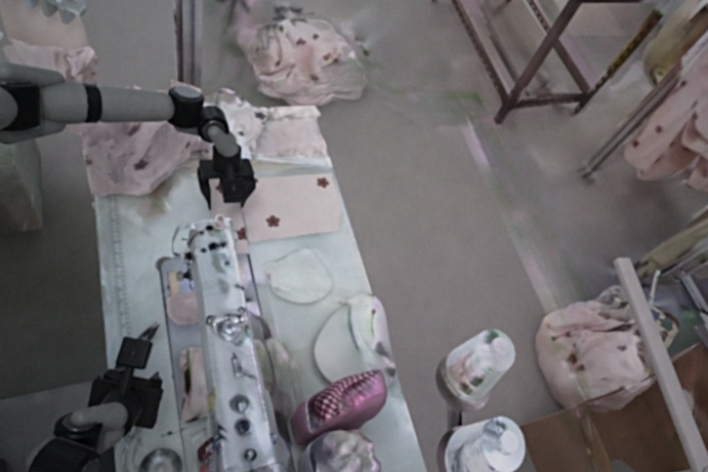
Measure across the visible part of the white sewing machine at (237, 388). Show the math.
Physical size: about 18.4 cm
Endpoints: (175, 396), (277, 383)
Size in the image = sqrt((277 - 175)^2 + (396 - 383)^2) = 103 px
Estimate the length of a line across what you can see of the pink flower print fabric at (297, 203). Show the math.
Physical size: about 22.8 cm
Endpoints: (242, 212), (338, 198)
Size in the image = sqrt((338 - 242)^2 + (212 - 198)^2) = 97 px
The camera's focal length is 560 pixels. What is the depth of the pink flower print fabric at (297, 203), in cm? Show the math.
Distance from the camera = focal length * physical size / size in the image = 560 * 22.8 / 97 = 131.6 cm
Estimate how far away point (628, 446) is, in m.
2.049
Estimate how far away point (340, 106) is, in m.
2.564
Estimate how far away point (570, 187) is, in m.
2.689
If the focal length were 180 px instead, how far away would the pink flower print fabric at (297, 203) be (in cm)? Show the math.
Distance from the camera = focal length * physical size / size in the image = 180 * 22.8 / 97 = 42.3 cm
